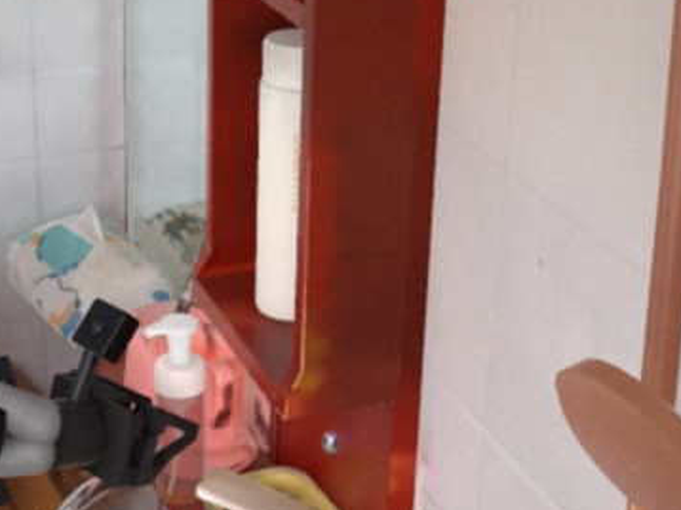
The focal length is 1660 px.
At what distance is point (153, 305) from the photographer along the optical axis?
5.397 ft

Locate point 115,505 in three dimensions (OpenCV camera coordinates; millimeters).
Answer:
(-267, 296, 1961)

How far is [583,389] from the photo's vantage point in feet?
2.09

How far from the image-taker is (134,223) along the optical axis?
76.48 inches

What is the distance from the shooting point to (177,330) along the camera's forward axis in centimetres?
141.6

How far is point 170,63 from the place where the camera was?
5.629ft

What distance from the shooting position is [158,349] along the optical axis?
1543 mm

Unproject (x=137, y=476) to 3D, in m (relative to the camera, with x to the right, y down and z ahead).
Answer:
(-0.167, 0.182, 1.363)

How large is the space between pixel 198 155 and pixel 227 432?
11.59 inches

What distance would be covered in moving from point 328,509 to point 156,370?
0.19 m

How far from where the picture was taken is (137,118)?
1.87 metres

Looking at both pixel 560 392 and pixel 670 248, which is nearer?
pixel 560 392

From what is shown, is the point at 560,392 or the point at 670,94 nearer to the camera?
the point at 560,392

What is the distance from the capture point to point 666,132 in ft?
2.45

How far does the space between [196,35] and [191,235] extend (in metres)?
0.22

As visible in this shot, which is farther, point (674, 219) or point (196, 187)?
point (196, 187)

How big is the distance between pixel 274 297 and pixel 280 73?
186mm
